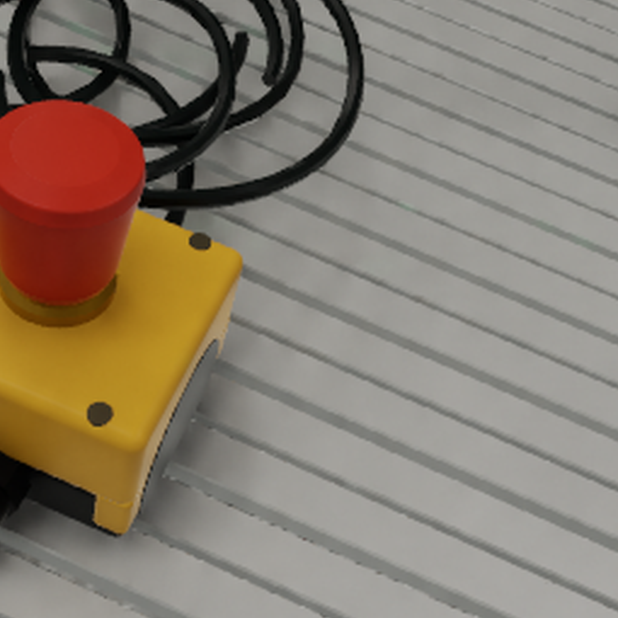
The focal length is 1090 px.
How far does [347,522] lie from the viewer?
315 mm

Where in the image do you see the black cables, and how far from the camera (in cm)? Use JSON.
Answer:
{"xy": [151, 199], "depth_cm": 31.6}

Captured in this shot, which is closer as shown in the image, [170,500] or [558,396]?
[170,500]

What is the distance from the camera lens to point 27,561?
0.941ft

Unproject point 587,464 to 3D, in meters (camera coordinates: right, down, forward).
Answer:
(0.088, 0.049, 0.347)

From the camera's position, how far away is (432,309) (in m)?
0.38

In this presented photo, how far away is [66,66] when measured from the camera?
1.337 ft

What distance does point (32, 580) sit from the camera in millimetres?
284

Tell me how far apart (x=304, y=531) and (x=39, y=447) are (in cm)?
8.5

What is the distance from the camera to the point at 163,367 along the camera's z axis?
270 millimetres

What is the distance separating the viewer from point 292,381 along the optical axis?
34.1 centimetres

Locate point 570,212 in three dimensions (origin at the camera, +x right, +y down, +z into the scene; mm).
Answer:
(100, -37, 419)

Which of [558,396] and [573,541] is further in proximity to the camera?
[558,396]

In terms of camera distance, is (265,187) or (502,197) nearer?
(265,187)

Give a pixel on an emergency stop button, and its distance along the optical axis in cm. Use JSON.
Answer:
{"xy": [52, 272], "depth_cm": 25.1}

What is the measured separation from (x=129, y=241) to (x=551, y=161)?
20.7cm

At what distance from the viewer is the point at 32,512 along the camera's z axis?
0.29 m

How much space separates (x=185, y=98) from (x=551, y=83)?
0.16m

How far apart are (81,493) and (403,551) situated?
0.09m
